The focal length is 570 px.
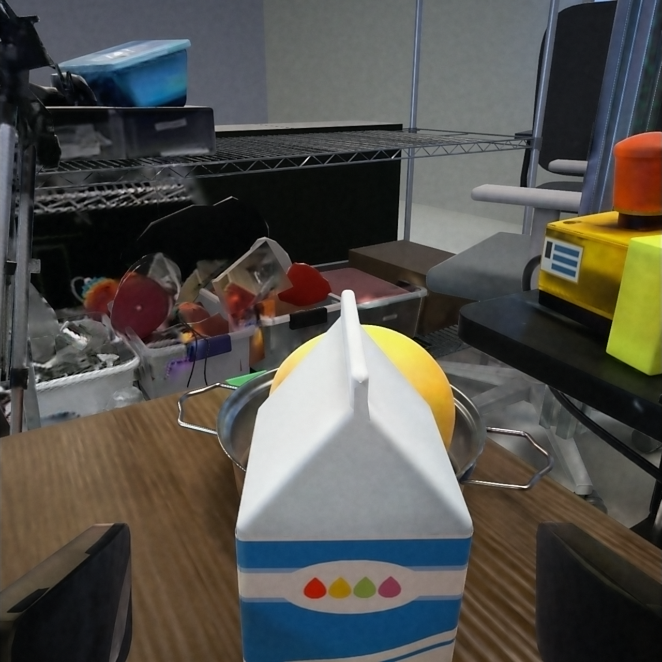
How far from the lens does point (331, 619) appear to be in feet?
0.329

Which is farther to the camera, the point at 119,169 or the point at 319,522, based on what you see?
the point at 119,169

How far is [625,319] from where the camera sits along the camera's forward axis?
27.7cm

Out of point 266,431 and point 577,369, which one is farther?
point 577,369

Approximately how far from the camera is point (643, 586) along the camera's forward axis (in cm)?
6.8

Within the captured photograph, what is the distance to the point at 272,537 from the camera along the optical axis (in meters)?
0.093

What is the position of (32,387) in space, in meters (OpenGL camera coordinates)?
(-0.575, -0.108, -1.097)

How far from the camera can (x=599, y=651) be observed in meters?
0.072

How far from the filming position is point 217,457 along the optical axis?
24.1cm

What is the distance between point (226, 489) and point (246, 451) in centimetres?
1.8

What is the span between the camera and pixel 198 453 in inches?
9.60

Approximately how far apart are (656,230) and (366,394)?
290 millimetres

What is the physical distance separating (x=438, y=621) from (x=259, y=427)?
49mm

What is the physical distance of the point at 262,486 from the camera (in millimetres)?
94

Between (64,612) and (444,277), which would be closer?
(64,612)

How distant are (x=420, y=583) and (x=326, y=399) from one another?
0.116ft

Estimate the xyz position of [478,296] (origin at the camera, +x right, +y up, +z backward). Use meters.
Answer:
(0.319, 0.074, -1.229)
